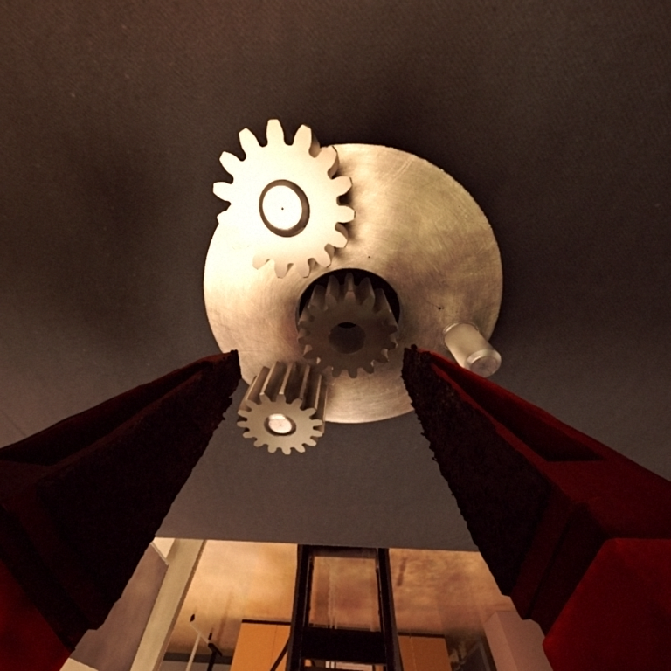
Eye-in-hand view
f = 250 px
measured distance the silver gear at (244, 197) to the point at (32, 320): 6 inches
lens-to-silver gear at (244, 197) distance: 3 inches
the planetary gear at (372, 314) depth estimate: 4 inches
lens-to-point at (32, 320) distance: 5 inches
